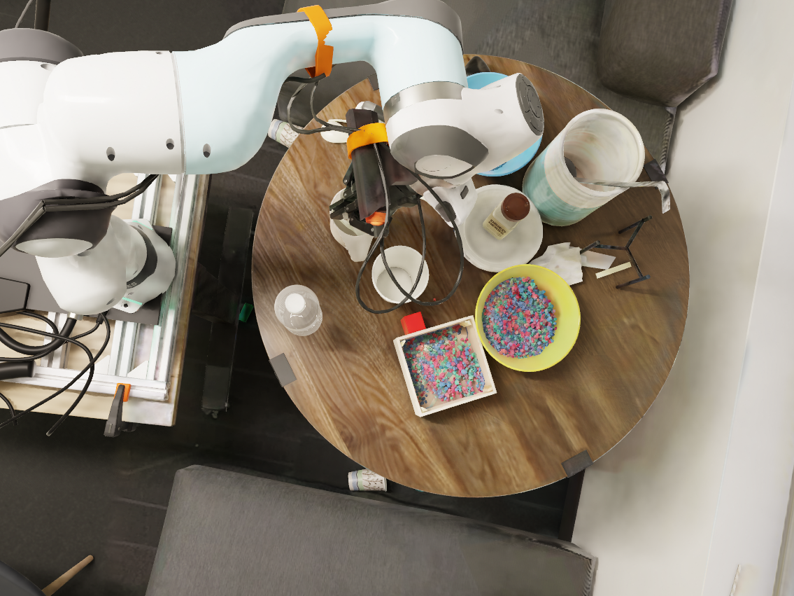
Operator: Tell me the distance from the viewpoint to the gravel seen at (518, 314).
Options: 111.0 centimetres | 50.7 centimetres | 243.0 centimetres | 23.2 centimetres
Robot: 111.0 centimetres
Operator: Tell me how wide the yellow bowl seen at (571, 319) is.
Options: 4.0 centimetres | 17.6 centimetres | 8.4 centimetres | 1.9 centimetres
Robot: 17.6 centimetres
